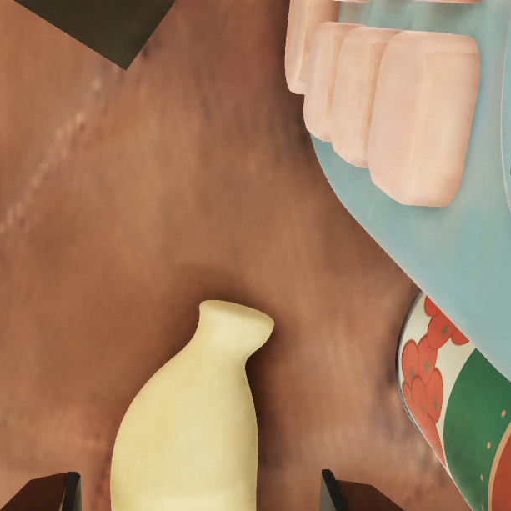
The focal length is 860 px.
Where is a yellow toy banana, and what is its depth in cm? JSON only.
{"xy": [164, 478], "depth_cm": 18.5}
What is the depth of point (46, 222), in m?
0.19
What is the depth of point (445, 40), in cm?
8.8
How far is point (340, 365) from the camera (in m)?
0.21
